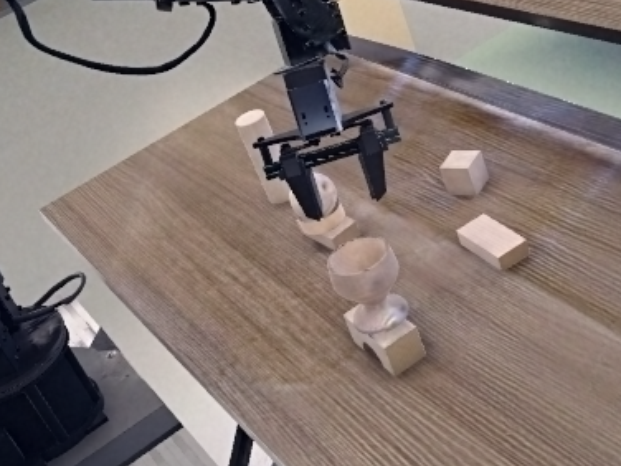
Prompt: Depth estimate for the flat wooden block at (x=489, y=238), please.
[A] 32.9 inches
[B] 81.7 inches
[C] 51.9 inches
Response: A

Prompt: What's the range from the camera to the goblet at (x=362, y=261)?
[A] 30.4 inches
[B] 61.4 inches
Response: A

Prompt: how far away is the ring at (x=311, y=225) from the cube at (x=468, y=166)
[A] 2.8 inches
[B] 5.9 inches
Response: B

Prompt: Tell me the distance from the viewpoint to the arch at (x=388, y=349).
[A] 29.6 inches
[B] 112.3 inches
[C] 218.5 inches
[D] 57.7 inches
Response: A

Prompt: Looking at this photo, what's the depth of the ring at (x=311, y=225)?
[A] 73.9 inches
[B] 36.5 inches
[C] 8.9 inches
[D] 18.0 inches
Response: B

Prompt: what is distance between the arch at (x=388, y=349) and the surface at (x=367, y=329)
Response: 0.9 inches

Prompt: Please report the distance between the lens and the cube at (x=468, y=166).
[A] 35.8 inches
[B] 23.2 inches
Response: A

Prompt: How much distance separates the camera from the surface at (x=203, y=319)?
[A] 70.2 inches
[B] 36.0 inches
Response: B

